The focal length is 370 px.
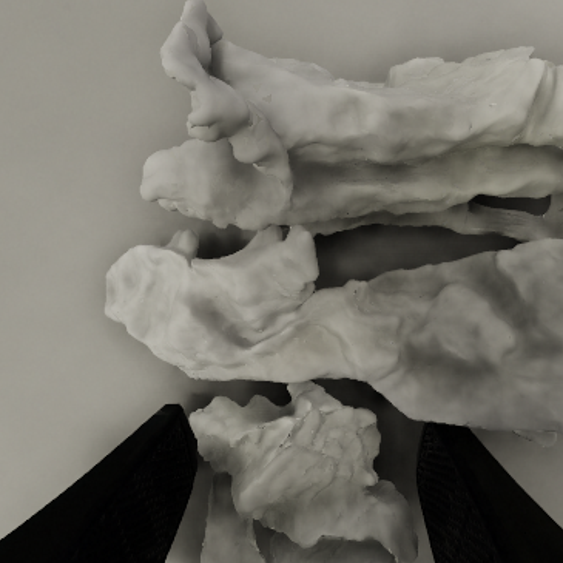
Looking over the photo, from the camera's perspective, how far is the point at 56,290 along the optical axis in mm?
103

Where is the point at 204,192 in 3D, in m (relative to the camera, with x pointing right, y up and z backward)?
(-0.012, 0.015, -0.067)

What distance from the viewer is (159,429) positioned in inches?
3.15

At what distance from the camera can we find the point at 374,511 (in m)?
0.070

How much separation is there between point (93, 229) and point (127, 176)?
16 millimetres

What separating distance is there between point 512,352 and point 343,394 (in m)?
0.043

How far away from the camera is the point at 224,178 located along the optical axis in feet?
0.220

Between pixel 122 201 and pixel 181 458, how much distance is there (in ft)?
0.208

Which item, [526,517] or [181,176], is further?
[181,176]

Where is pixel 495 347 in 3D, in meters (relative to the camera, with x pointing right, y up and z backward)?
(0.041, -0.012, -0.062)

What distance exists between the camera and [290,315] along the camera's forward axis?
7.7 cm

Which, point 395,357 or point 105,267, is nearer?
point 395,357

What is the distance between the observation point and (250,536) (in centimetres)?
8.2

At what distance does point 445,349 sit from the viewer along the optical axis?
0.066m

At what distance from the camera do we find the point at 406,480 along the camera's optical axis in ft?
0.294

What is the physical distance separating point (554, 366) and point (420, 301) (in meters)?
0.027

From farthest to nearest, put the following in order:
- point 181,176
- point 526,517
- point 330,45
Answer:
1. point 330,45
2. point 181,176
3. point 526,517
